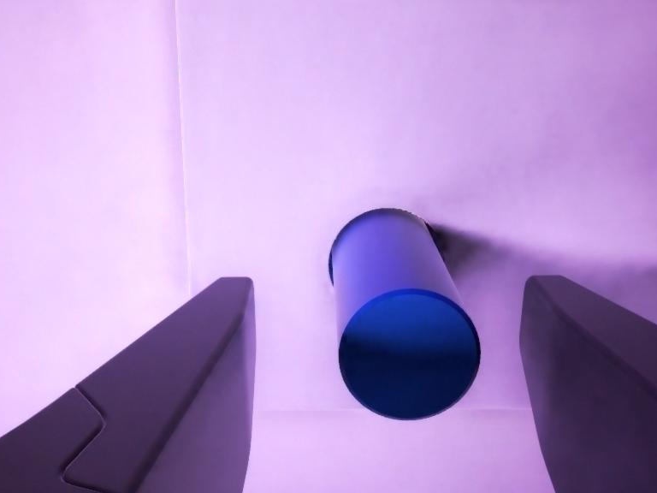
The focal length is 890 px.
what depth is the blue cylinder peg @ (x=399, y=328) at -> 98 mm
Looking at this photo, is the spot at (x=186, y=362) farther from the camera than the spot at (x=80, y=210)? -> nope
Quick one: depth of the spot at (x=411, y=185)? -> 131 mm
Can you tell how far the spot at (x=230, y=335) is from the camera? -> 88 mm
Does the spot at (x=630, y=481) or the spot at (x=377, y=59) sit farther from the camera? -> the spot at (x=377, y=59)
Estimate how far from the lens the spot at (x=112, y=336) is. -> 151 mm
